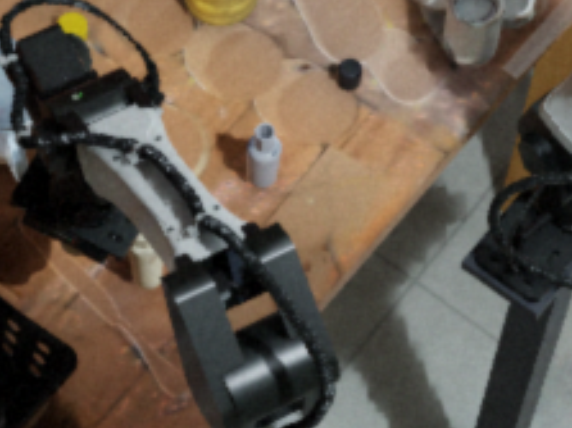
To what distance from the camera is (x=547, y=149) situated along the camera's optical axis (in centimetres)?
221.2

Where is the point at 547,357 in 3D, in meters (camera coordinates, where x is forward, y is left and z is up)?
(2.613, -0.255, -0.140)

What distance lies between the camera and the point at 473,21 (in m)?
2.36

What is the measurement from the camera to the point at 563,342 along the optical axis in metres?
3.18

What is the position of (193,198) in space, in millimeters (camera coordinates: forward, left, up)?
(1826, 63, 11)

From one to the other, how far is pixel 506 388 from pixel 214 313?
3.005 ft

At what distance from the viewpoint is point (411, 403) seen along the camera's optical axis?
10.277ft

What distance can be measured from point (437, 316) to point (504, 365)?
566 mm

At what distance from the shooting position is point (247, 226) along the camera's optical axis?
181.5cm

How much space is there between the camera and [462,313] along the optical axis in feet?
10.46

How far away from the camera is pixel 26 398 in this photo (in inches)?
87.95

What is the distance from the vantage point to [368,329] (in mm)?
3173

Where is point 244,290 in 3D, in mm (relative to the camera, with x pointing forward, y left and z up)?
(1796, 28, -52)

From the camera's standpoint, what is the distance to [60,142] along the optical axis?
1917mm

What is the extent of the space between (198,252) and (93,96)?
0.20 metres
